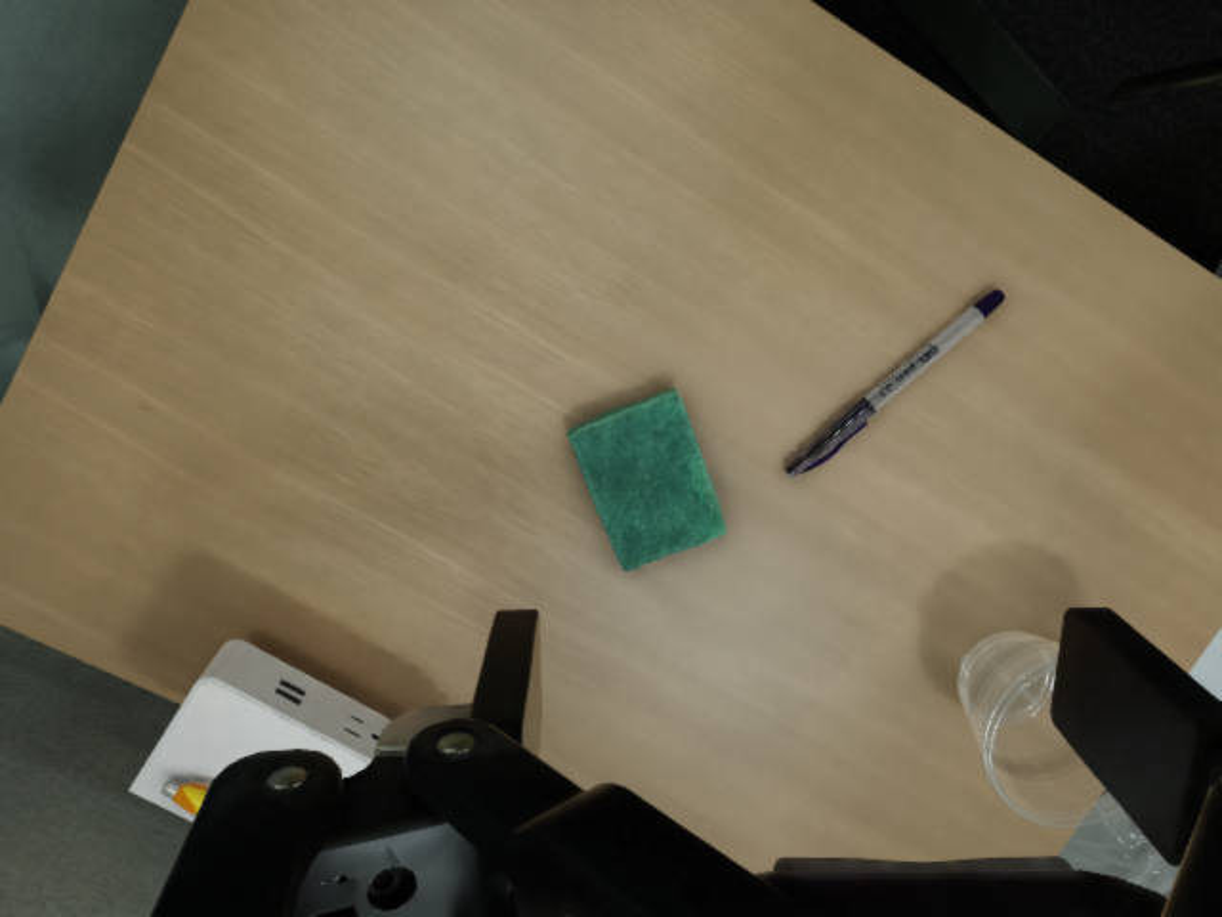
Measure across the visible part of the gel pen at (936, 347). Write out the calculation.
Actual size ~ 8.9 cm
Edge pixels: (870, 404), (1002, 292)
Apparent size = sqrt((1002 - 870)**2 + (404 - 292)**2) = 173 px
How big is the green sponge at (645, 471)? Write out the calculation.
Actual size ~ 8.3 cm
Edge pixels: (620, 406), (676, 551)
Apparent size = sqrt((676 - 620)**2 + (551 - 406)**2) = 155 px
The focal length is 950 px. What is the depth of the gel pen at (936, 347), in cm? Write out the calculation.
Distance from the camera = focal length * actual size / apparent size = 950 * 8.9 / 173 = 48.9 cm
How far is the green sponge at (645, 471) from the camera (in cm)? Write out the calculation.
Distance from the camera = focal length * actual size / apparent size = 950 * 8.3 / 155 = 50.9 cm
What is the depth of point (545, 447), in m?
0.504
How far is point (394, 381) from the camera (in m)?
0.489
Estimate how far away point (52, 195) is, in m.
0.746
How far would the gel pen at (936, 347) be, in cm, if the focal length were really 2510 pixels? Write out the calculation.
Distance from the camera = focal length * actual size / apparent size = 2510 * 8.9 / 173 = 129.1 cm
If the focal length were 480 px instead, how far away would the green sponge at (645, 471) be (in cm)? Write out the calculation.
Distance from the camera = focal length * actual size / apparent size = 480 * 8.3 / 155 = 25.7 cm
